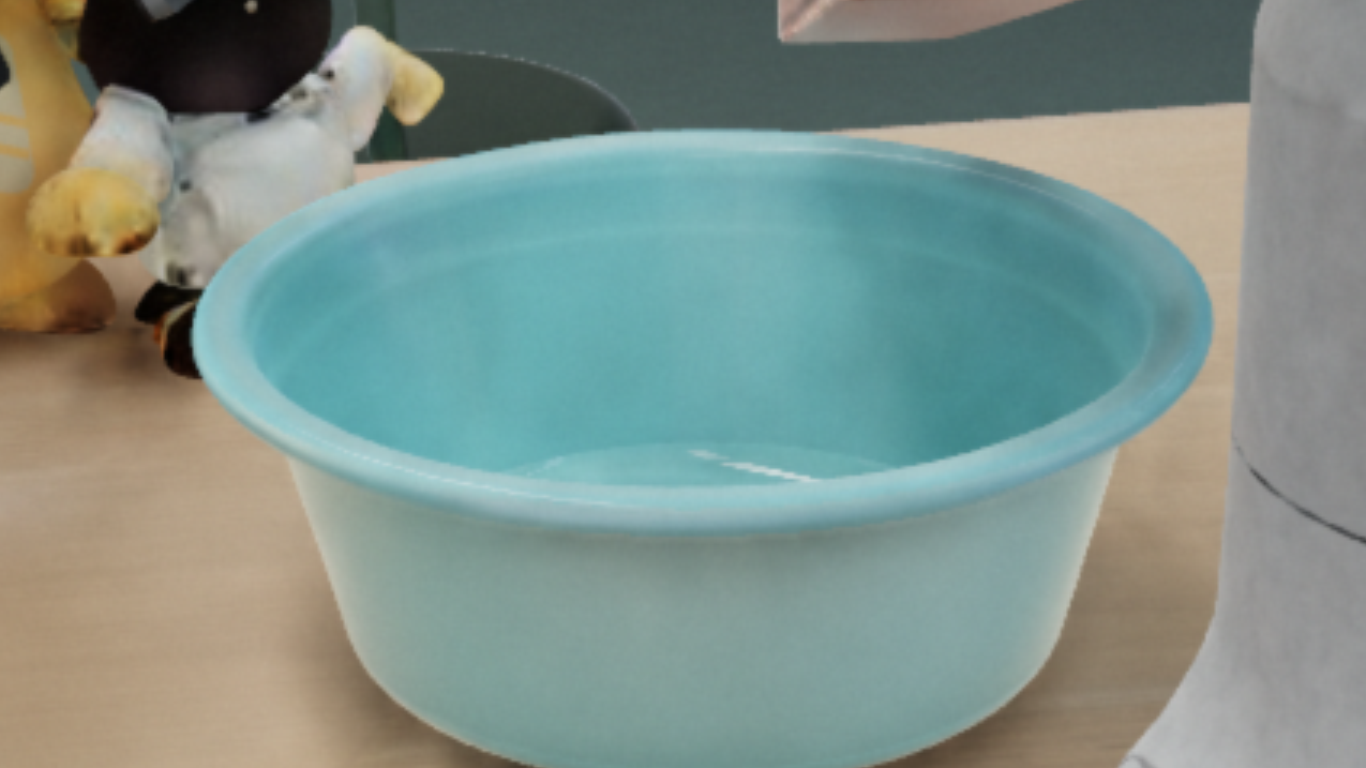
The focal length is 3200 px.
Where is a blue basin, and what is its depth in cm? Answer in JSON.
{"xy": [785, 374], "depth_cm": 85.5}
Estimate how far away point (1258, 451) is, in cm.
51.2
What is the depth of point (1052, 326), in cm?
79.8
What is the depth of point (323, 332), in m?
0.80
